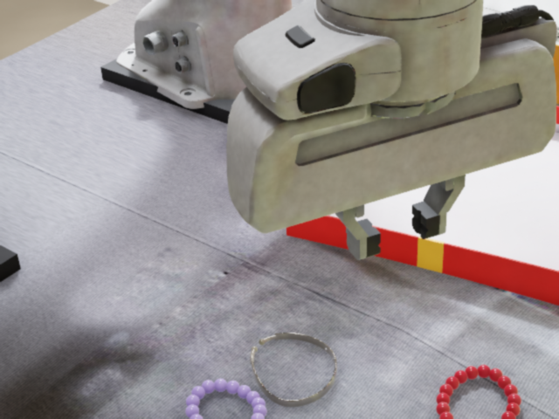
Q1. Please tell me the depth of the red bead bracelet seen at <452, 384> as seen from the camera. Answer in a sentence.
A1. Its depth is about 70.1 centimetres.

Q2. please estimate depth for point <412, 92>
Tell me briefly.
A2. 50.8 centimetres, roughly.

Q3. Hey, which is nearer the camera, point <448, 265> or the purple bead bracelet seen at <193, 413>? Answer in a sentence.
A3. Pretty sure it's the purple bead bracelet seen at <193, 413>.

